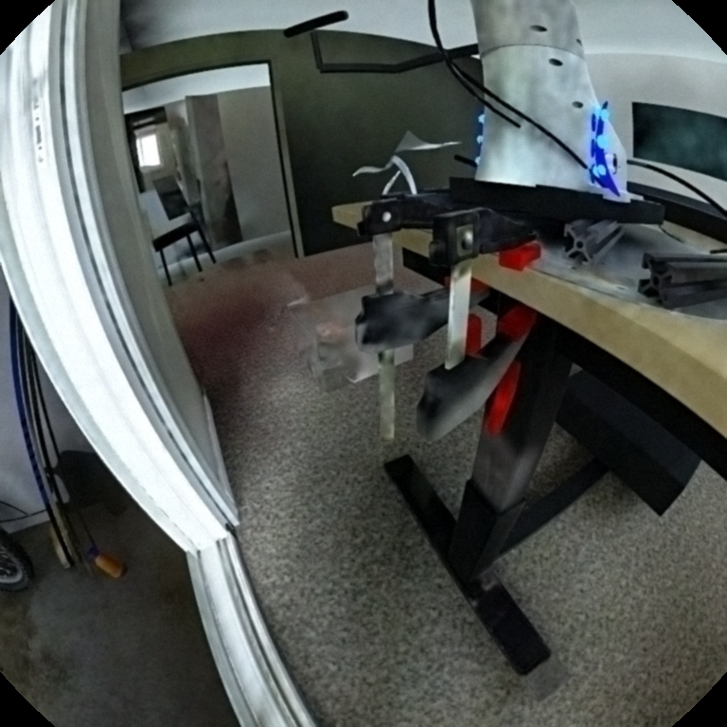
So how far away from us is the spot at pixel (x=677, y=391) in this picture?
Roughly 105 mm.
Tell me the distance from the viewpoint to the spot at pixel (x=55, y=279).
Roughly 325 mm.
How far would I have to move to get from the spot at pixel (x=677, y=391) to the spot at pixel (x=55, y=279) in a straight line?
Roughly 662 mm.
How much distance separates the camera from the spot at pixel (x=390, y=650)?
Roughly 492 mm.
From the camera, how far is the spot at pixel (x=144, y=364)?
Roughly 500 mm.
